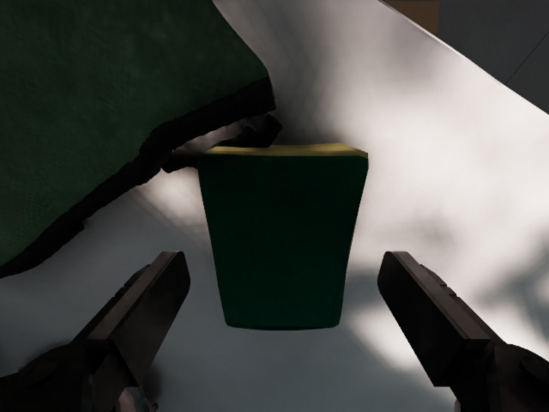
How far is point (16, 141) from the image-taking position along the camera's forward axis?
0.279ft

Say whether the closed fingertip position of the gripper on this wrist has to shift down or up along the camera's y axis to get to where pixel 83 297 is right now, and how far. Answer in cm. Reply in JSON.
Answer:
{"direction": "down", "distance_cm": 4.4}

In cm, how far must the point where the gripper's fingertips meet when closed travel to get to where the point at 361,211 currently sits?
5.7

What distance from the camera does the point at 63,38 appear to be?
0.227 ft

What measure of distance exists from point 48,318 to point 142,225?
130 millimetres

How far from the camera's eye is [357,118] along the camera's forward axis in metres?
0.09

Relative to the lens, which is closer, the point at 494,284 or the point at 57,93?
the point at 57,93

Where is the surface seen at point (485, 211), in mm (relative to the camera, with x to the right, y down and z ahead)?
(125, 3, 112)

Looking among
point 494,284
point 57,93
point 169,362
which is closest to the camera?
point 57,93

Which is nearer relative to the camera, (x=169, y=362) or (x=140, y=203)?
(x=140, y=203)

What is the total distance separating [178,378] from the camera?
19.2 centimetres

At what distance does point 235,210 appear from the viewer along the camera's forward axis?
82 mm

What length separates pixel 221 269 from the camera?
3.73 inches

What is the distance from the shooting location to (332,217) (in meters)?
0.08

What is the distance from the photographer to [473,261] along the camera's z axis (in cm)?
12.7

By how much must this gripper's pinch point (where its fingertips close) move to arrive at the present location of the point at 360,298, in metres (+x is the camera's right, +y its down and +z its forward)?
(0.060, 0.044, 0.052)

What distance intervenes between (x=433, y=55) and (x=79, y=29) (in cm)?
13.6

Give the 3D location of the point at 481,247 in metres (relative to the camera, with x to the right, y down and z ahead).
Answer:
(0.134, 0.027, 0.122)

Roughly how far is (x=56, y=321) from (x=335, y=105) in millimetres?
256

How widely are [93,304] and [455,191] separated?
0.845ft

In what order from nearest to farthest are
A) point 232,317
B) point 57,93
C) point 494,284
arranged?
point 57,93
point 232,317
point 494,284

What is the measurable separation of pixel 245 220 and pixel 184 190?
0.05m

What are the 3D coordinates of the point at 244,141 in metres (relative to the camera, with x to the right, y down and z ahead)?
(-0.013, -0.027, 0.083)

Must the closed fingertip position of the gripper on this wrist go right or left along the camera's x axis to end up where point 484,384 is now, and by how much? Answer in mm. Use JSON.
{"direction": "right", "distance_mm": 43}

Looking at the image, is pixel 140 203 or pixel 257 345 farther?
pixel 257 345

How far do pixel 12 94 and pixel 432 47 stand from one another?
169mm

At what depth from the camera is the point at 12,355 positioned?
0.18 m
